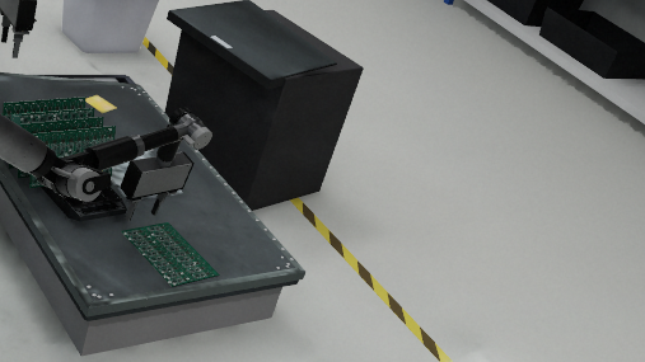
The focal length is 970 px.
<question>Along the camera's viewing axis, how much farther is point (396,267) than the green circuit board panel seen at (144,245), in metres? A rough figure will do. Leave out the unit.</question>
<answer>0.6</answer>
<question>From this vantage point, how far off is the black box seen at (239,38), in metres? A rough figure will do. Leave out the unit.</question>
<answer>2.8</answer>
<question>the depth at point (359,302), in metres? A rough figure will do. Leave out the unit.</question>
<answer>2.6</answer>
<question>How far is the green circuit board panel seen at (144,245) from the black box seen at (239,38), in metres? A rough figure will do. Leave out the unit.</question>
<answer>0.8</answer>
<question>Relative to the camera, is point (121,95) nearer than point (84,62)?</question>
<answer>yes</answer>
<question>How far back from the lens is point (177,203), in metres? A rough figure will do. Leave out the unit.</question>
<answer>2.5</answer>
